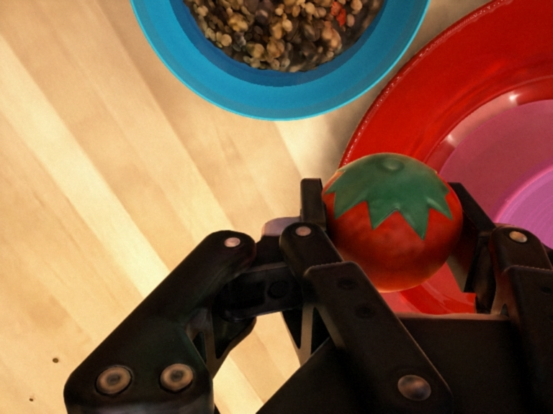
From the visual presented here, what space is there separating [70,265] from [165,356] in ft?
0.794

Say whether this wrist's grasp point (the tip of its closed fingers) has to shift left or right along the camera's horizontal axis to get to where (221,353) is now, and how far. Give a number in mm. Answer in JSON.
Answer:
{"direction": "left", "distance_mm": 50}

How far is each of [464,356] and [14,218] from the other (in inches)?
10.89

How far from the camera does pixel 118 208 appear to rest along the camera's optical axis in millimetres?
277

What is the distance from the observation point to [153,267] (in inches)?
11.63

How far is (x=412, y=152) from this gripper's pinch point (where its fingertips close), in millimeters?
96

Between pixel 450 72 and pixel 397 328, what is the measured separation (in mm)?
181

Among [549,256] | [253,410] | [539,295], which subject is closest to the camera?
[539,295]

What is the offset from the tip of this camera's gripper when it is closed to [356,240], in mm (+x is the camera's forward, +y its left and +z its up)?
(-37, 14, -11)

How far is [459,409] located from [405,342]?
0.013 m

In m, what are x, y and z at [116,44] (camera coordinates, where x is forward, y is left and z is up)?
(0.236, 0.083, 0.085)

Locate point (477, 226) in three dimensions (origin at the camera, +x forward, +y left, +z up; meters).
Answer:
(0.129, -0.057, -0.006)

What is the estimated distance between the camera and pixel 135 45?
236mm

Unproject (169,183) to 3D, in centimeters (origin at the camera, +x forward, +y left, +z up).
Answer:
(27.0, 6.4, 1.4)

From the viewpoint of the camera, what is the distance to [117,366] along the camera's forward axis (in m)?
0.078

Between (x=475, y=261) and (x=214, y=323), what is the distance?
76mm

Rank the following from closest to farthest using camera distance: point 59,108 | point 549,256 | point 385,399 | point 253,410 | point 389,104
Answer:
point 385,399 < point 549,256 < point 389,104 < point 59,108 < point 253,410

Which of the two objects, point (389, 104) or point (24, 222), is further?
point (24, 222)

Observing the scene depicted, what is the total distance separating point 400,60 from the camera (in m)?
0.242

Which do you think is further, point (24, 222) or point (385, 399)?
point (24, 222)

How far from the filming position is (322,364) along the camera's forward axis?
82 millimetres

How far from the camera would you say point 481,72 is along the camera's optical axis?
0.228 metres

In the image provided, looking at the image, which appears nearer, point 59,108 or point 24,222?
point 59,108

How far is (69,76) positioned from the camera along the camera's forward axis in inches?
9.54

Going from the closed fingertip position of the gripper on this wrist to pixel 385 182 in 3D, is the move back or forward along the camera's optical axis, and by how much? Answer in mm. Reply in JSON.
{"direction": "back", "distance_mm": 37}

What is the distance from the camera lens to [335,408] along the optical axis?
0.239 feet

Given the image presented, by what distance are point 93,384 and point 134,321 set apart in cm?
1.5
